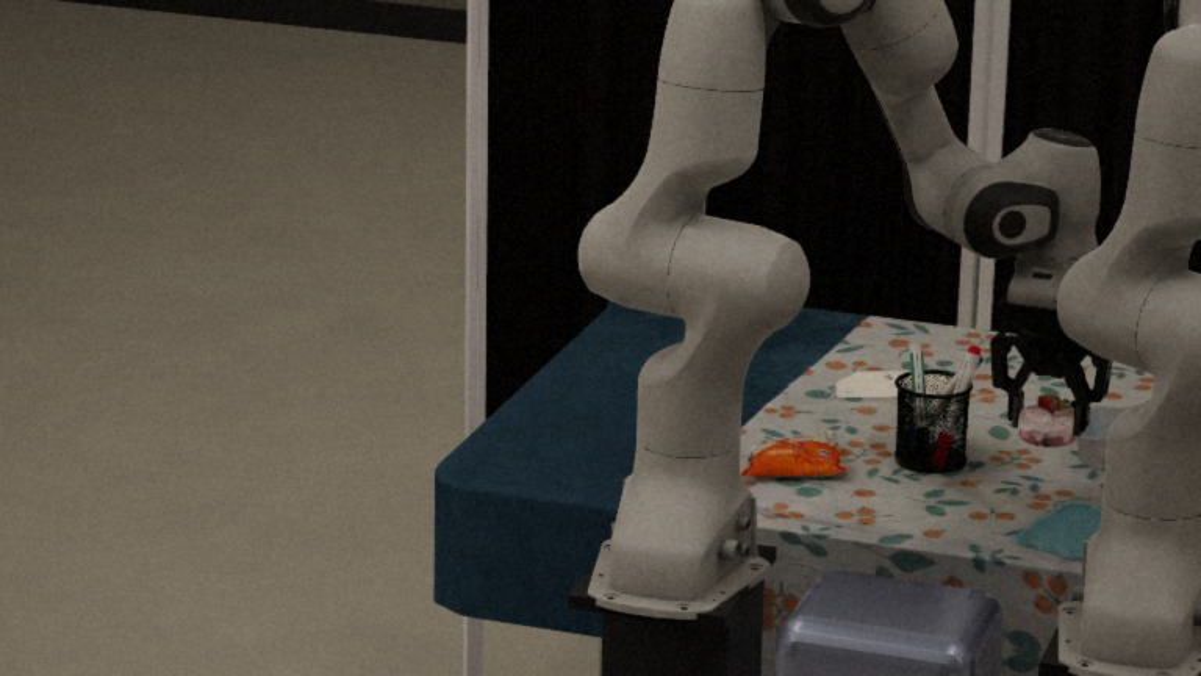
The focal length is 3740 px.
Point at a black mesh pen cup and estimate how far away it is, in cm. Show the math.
Location: (910, 463)
Edge pixels: (897, 420), (967, 422)
Span in the image = √((967 − 897)² + (422 − 420)²) = 70 px
Actual span ≈ 8.0 cm
Depth = focal length × actual span / span in the image = 3740 × 8.0 / 70 = 427.4 cm
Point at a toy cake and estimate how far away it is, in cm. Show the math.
Location: (1040, 418)
Edge pixels: (1018, 419), (1074, 421)
Span in the image = √((1074 − 1018)² + (421 − 419)²) = 56 px
Actual span ≈ 6.3 cm
Depth = focal length × actual span / span in the image = 3740 × 6.3 / 56 = 420.8 cm
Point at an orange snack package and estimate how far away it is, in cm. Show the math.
Location: (782, 460)
Edge pixels: (749, 459), (839, 450)
Span in the image = √((839 − 749)² + (459 − 450)²) = 90 px
Actual span ≈ 10.8 cm
Depth = focal length × actual span / span in the image = 3740 × 10.8 / 90 = 448.8 cm
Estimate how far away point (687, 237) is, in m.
3.858
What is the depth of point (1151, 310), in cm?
371.4
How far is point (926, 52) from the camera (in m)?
3.930
